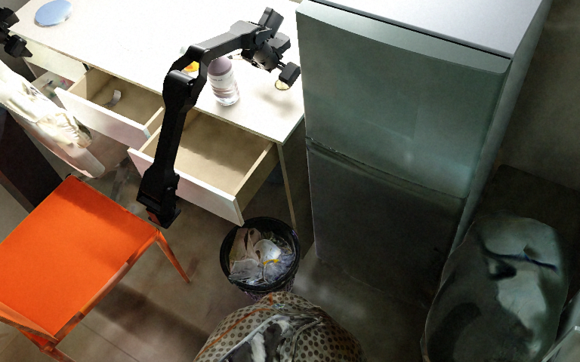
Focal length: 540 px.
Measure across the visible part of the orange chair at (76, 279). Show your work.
Physical size ≈ 48.7 cm
Opposite edges: (22, 333), (140, 218)
Size in the image = sqrt((140 - 22)^2 + (333 - 218)^2) = 165 px
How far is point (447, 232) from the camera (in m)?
1.51
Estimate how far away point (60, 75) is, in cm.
200.7
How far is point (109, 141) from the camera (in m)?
1.93
